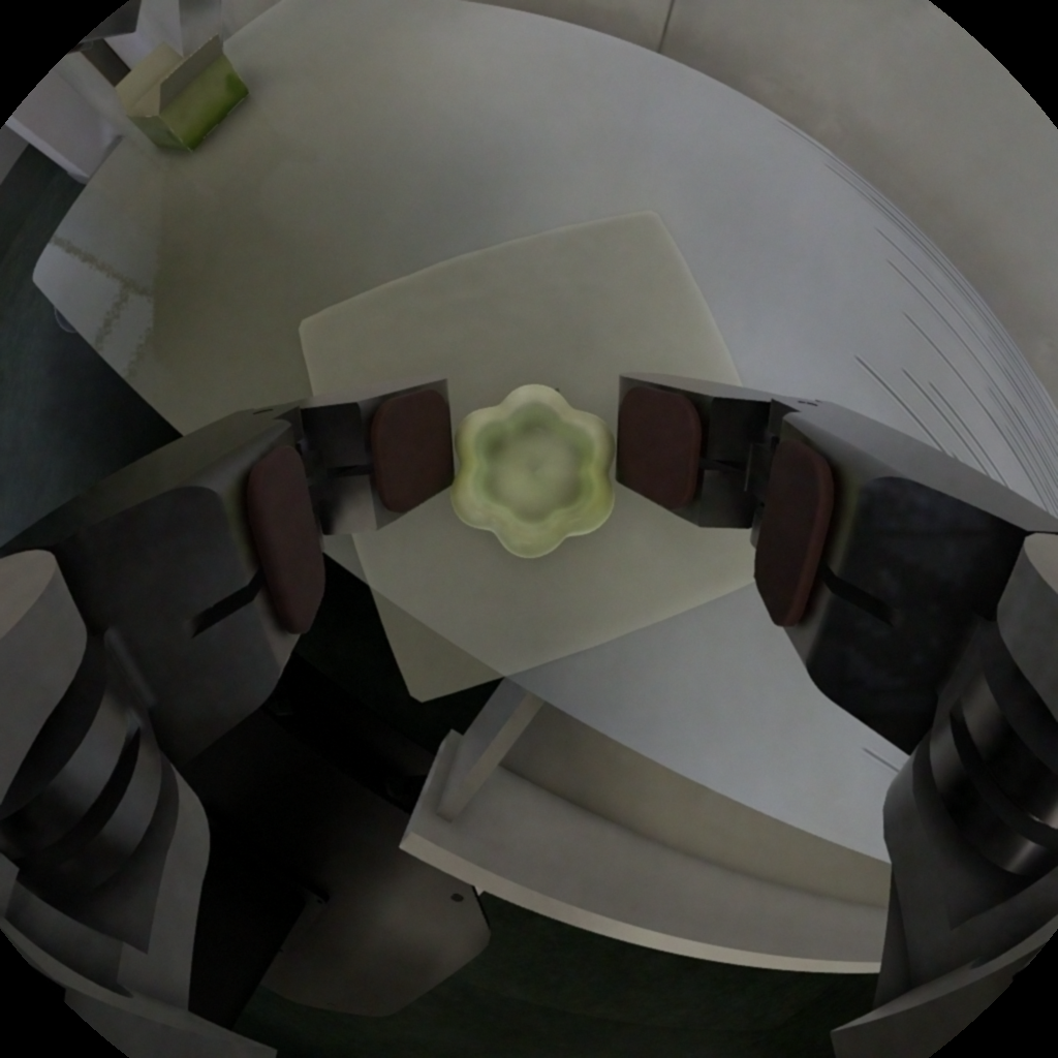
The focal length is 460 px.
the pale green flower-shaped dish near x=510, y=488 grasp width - 2.0 inches
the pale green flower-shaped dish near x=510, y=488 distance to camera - 5.8 inches
